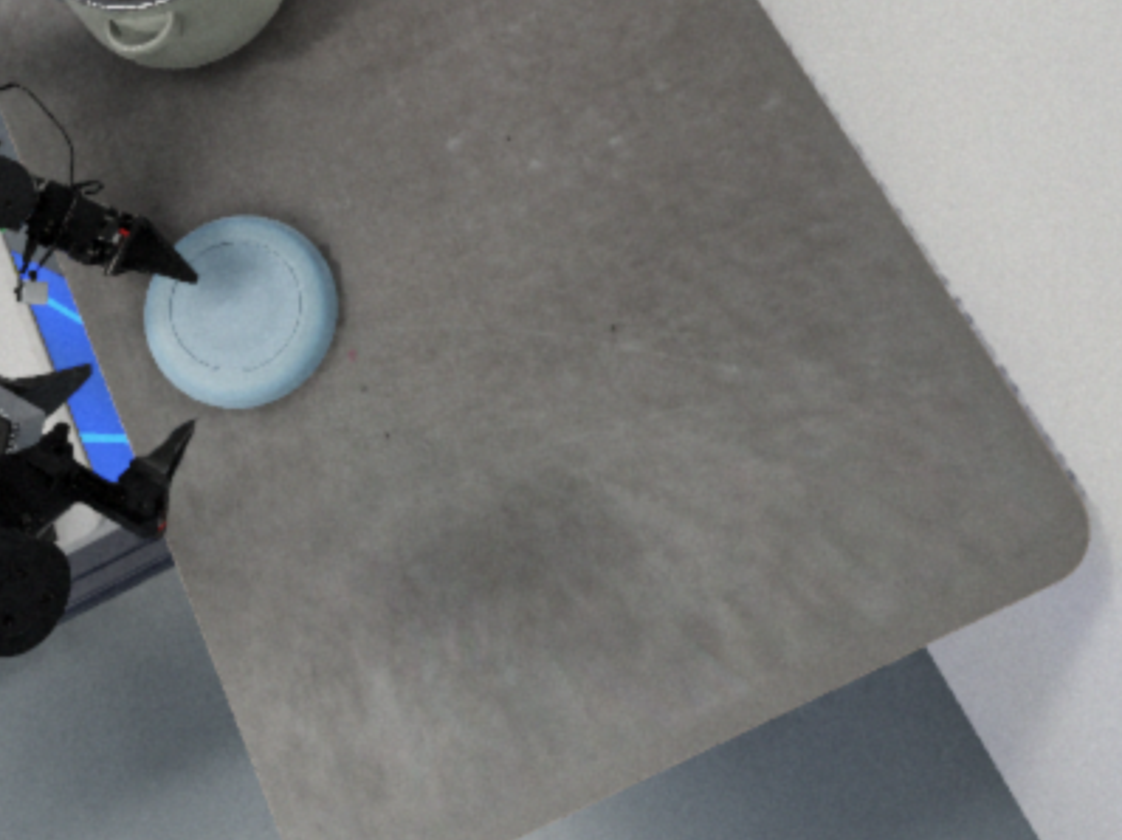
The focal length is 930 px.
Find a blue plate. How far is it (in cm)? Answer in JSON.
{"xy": [243, 303], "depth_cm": 91.4}
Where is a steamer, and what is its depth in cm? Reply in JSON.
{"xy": [159, 15], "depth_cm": 90.1}
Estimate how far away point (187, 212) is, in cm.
98.7
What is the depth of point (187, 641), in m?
1.656
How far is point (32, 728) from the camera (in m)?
1.668
